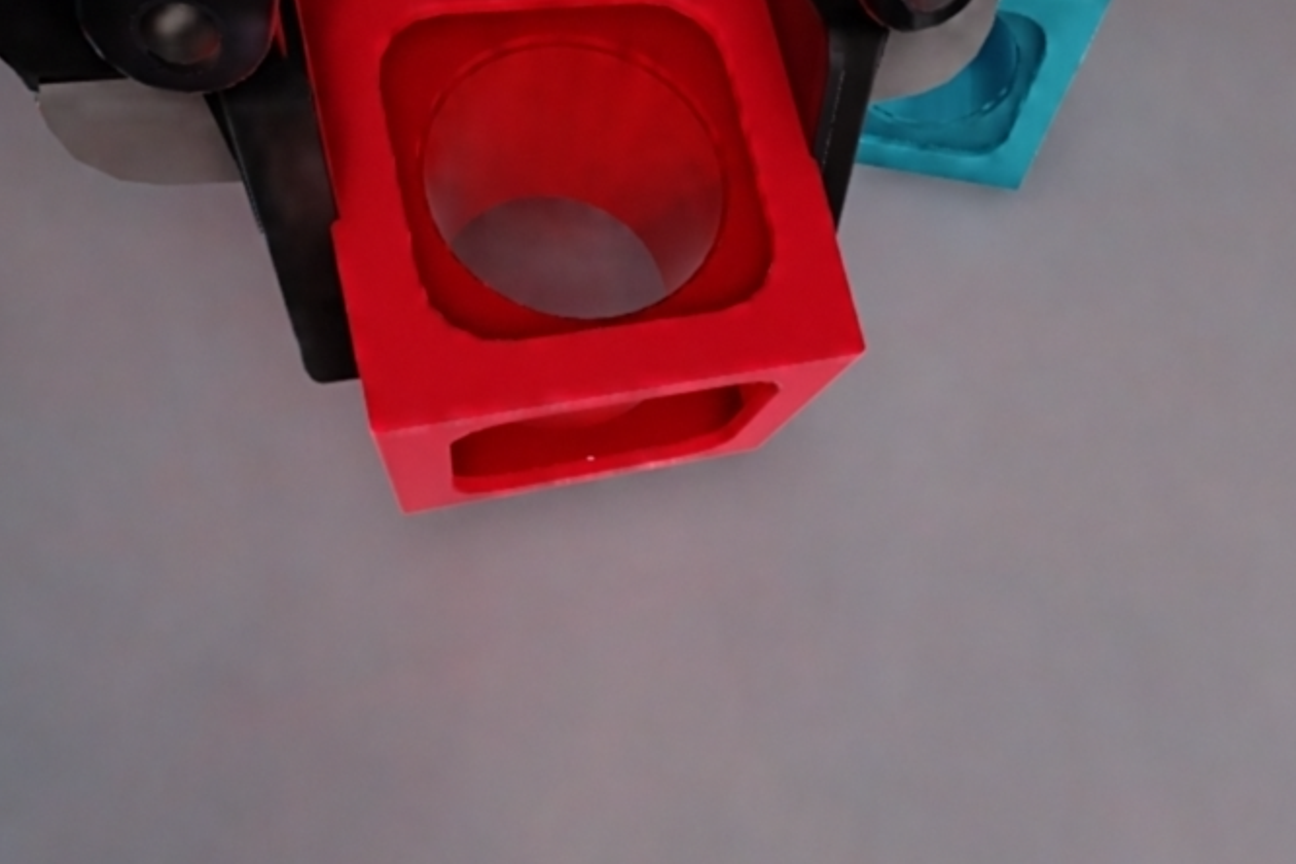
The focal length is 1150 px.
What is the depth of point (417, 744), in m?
0.145
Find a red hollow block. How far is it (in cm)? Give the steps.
Pixel: (656, 37)
Endpoints: (333, 236), (806, 147)
Size in the image = √((806 - 333)² + (236 - 147)²) = 481 px
True size ≈ 4.4 cm
Depth = focal length · true size / size in the image = 1150 · 4.4 / 481 = 10.5 cm
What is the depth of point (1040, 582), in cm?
17.4
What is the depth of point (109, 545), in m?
0.149
